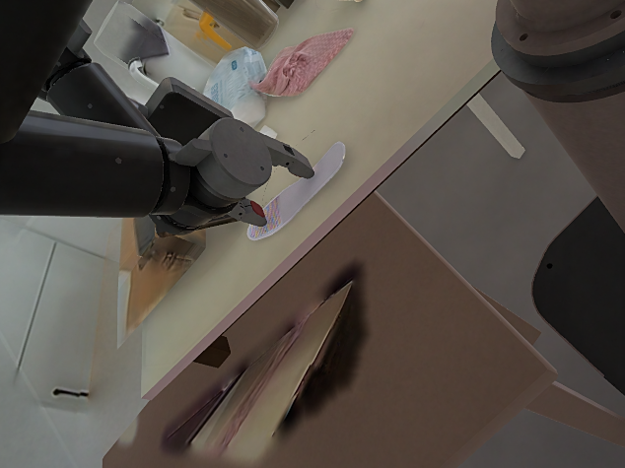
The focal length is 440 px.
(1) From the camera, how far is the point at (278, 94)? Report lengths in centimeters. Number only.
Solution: 95.0
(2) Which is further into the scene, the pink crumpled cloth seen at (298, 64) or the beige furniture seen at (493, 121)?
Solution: beige furniture
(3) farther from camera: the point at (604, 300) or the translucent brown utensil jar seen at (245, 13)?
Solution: translucent brown utensil jar seen at (245, 13)
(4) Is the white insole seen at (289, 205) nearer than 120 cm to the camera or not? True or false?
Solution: True
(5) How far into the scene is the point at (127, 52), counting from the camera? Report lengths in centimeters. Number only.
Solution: 108.7
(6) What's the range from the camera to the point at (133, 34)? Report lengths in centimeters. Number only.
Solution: 107.1
